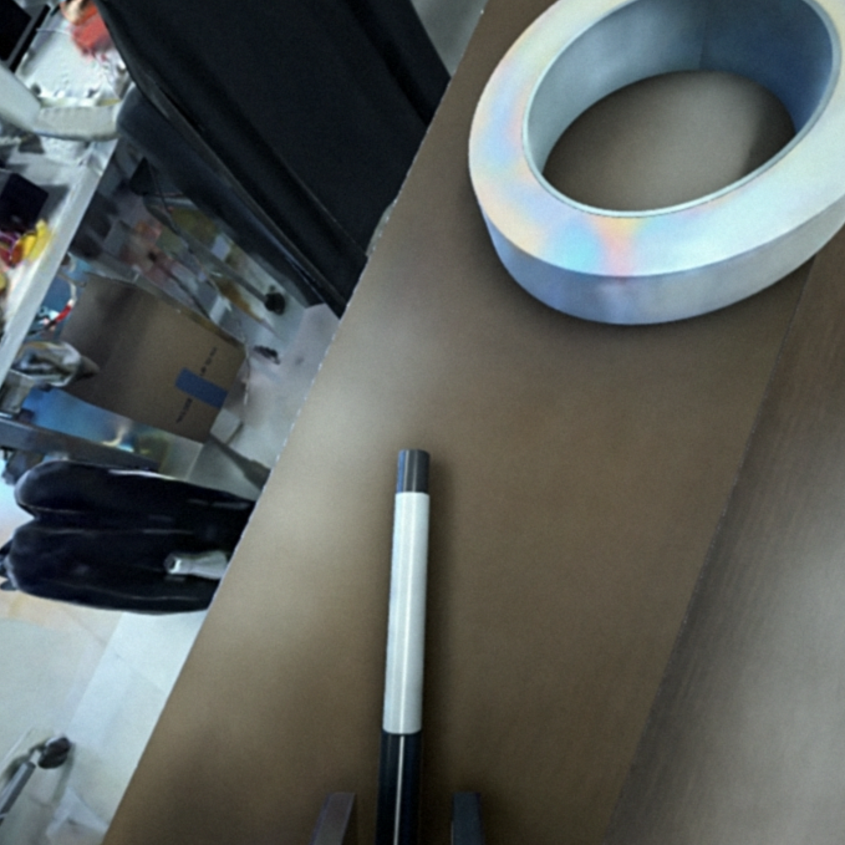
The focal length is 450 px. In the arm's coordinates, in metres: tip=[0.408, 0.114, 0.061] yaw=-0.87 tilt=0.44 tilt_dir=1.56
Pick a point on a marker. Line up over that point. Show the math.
Marker: at (397, 690)
Where the gripper would land: (415, 817)
Error right in the picture ≈ -0.002 m
Error up in the picture ≈ 0.033 m
Picture right, in the arm's axes = (cos(yaw), sin(yaw)) = (cos(-0.87), sin(-0.87)) = (0.645, -0.764)
Picture up, in the arm's axes = (-sin(yaw), cos(yaw)) = (0.764, 0.645)
Move = error right × picture right + error up × picture up = -0.002 × (0.645, -0.764) + 0.033 × (0.764, 0.645) = (0.024, 0.023) m
Target = tip + move = (0.408, 0.114) + (0.024, 0.023) = (0.432, 0.137) m
Length of the move = √(0.024² + 0.023²) = 0.033 m
Already lined up (within 0.02 m)? 0.033 ≥ 0.02, so no
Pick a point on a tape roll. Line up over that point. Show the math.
Tape roll: at (578, 59)
Where the gripper would land: (415, 817)
Error right in the picture ≈ 0.060 m
Error up in the picture ≈ 0.225 m
Picture right, in the arm's axes = (cos(yaw), sin(yaw)) = (cos(-0.87), sin(-0.87)) = (0.645, -0.764)
Picture up, in the arm's axes = (-sin(yaw), cos(yaw)) = (0.764, 0.645)
Move = error right × picture right + error up × picture up = 0.060 × (0.645, -0.764) + 0.225 × (0.764, 0.645) = (0.211, 0.099) m
Target = tip + move = (0.408, 0.114) + (0.211, 0.099) = (0.619, 0.213) m
Length of the move = √(0.211² + 0.099²) = 0.233 m
Already lined up (within 0.02 m)? 0.233 ≥ 0.02, so no
